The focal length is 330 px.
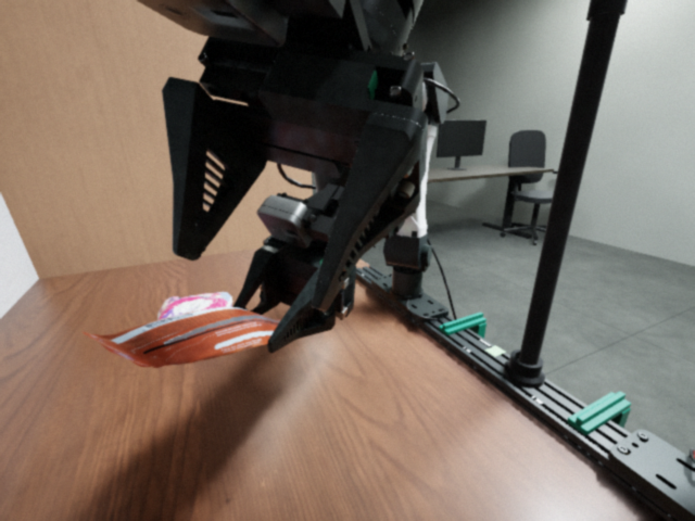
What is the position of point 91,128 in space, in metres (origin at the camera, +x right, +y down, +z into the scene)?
(-0.643, -0.332, 0.826)

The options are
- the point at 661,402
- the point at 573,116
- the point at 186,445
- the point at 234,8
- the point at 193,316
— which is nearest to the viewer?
the point at 234,8

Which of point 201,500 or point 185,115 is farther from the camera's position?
point 201,500

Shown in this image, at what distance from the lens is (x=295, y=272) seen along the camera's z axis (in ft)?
1.050

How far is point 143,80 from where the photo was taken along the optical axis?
0.835 meters

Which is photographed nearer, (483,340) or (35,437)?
(35,437)

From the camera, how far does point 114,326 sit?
2.167ft

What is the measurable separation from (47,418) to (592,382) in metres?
1.920

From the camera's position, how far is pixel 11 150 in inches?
30.74

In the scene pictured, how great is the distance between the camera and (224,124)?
162 mm

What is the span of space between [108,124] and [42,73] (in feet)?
0.486

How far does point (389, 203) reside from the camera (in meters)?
0.159

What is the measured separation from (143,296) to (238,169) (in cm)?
74.7

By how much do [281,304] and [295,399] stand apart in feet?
0.967

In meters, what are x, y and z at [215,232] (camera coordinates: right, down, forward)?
(-0.071, -0.015, 0.176)

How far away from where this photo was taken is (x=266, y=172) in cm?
103.4

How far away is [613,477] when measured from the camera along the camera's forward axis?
35.5cm
